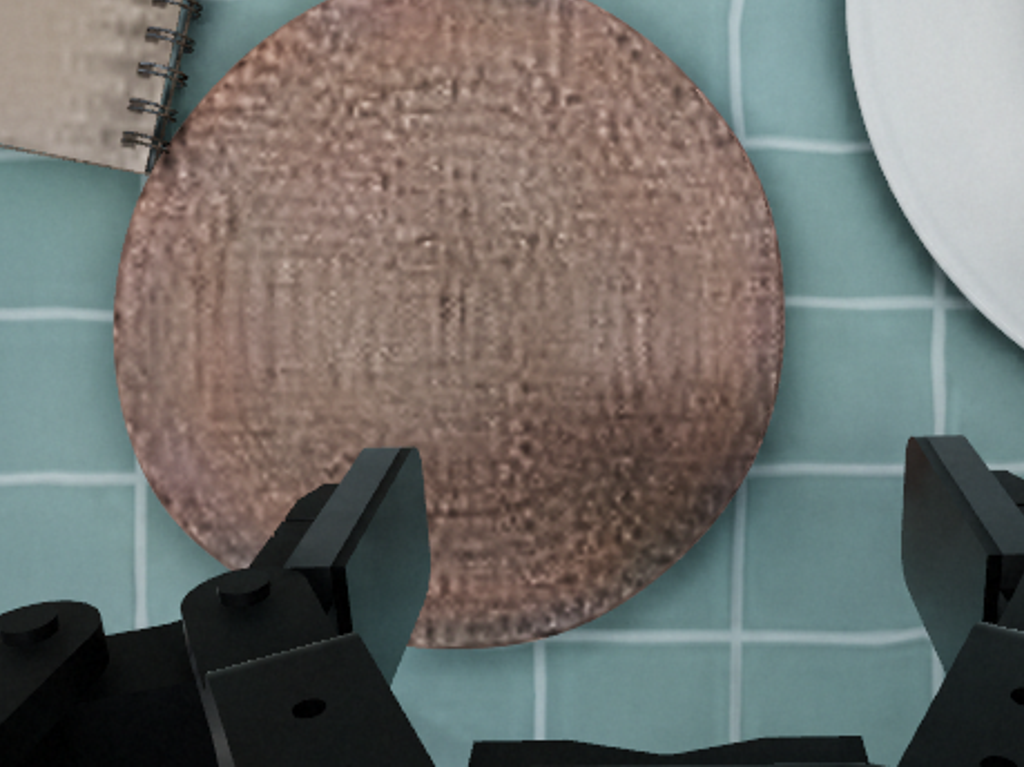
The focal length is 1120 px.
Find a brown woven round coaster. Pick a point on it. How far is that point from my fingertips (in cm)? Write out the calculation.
Where the fingertips would meet: at (663, 507), depth ≈ 15.5 cm
Brown woven round coaster: at (505, 302), depth ≈ 26.0 cm
Ahead = object depth − fingertip depth = 26.0 − 15.5 = 10.5 cm
Right of the fingertips ≈ -3.4 cm
Down from the fingertips ≈ -3.4 cm
Total distance = √(ahead² + right² + down²) = √(10.5² + (-3.4)² + (-3.4)²) = 11.5 cm
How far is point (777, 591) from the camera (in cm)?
26.4
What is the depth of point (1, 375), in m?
0.27
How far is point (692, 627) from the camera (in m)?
0.26
